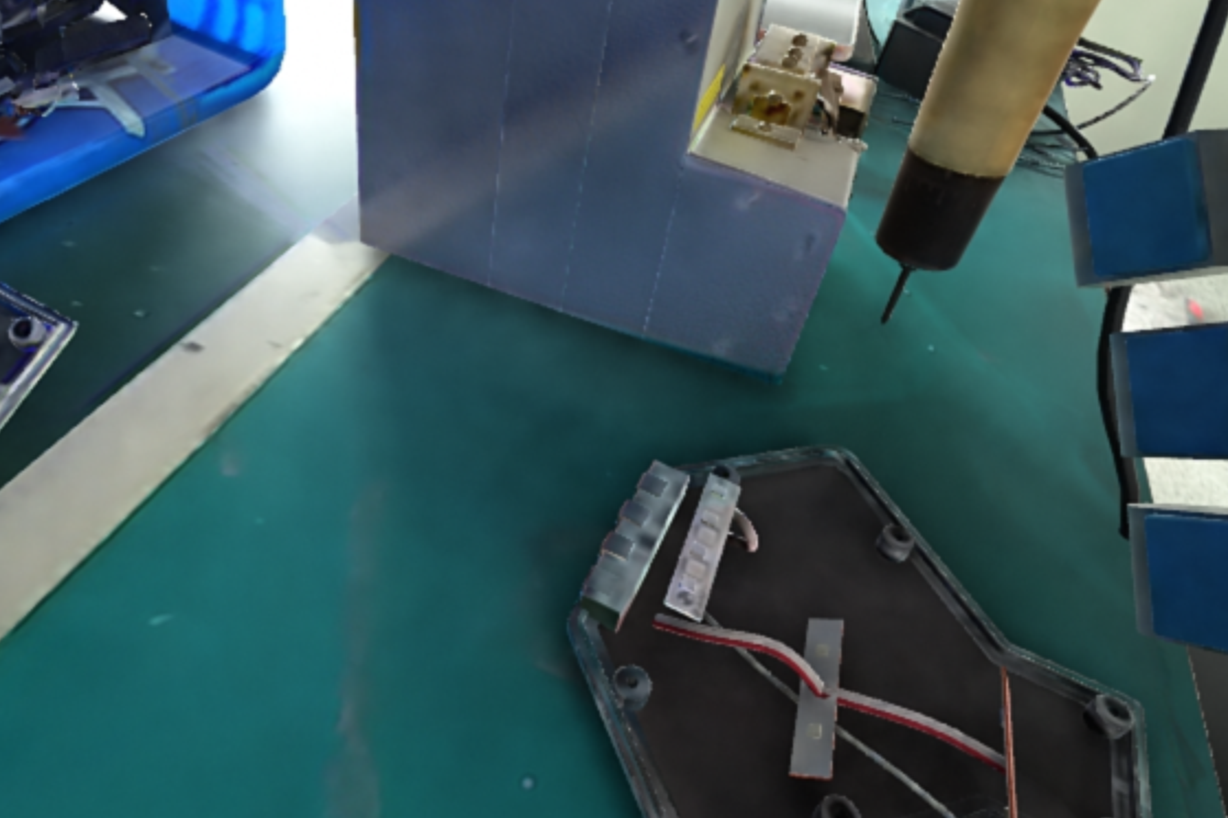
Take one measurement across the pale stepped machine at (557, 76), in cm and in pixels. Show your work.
Physical size ≈ 18.9 cm
Edges: (354, 27), (860, 149)
Apparent size = √((860 − 354)² + (149 − 27)²) = 520 px
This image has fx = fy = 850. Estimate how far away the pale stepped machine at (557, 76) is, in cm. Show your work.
Distance = focal length × physical size ÷ apparent size = 850 × 18.9 ÷ 520 = 30.9 cm
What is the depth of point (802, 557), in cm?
26.3
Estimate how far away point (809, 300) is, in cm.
29.6
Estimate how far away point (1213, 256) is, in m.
0.146
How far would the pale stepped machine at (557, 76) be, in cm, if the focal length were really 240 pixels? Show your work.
Distance = focal length × physical size ÷ apparent size = 240 × 18.9 ÷ 520 = 8.7 cm
